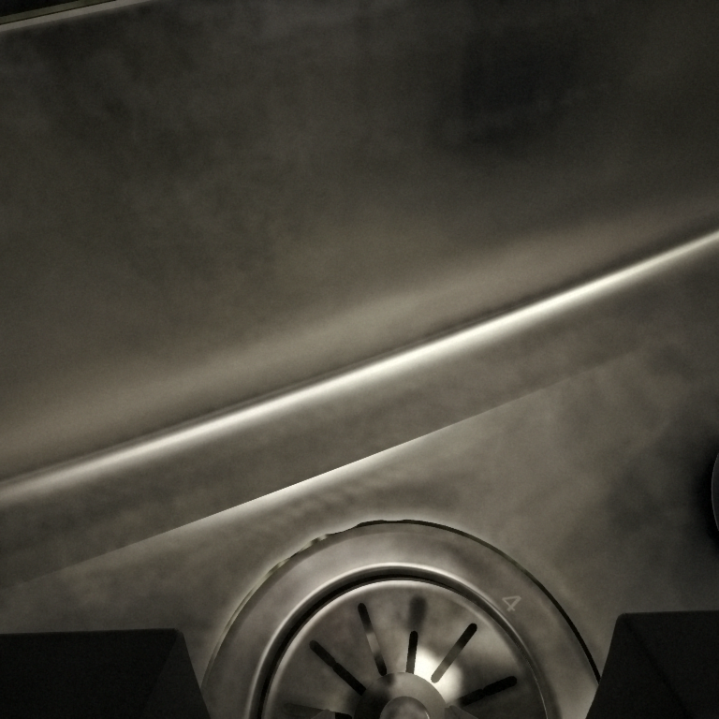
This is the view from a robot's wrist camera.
[request] Give me the range from the camera to the spot at x=682, y=377.
[reply] 8.5in, roughly.
[request] At what distance from the camera does the spot at x=77, y=559 appear?
[reply] 7.3in, roughly.
[request] What is the direct line distance between the spot at x=674, y=491 and the spot at x=682, y=377?
[reply] Looks like 1.8in.
[request] Work out which of the spot at x=140, y=177 and the spot at x=542, y=149 is closer to the camera.
[reply] Looks like the spot at x=140, y=177.
[request] How far away does the spot at x=361, y=648 sit from the point where this was shot?
[reply] The spot at x=361, y=648 sits about 7.3in away.
[request] camera to the spot at x=674, y=491 distance pls
[reply] It's 7.7in away.
[request] What distance separates the spot at x=574, y=168 from the camera?
[reply] The depth is 7.3in.
